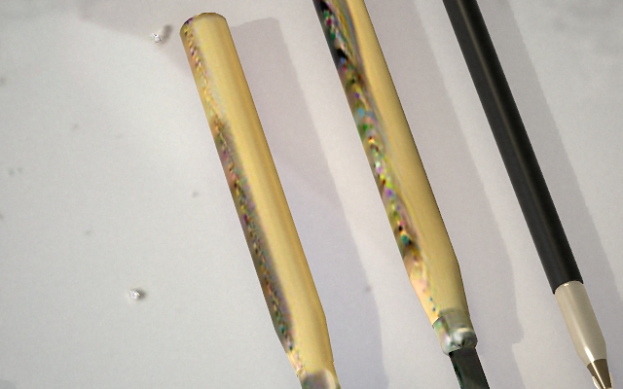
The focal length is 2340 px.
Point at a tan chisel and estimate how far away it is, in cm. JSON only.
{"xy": [310, 366], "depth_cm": 54.6}
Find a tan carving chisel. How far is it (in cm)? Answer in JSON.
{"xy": [384, 137], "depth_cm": 57.4}
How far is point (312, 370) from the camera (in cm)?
54.5
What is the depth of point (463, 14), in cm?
59.8
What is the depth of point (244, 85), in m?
0.58
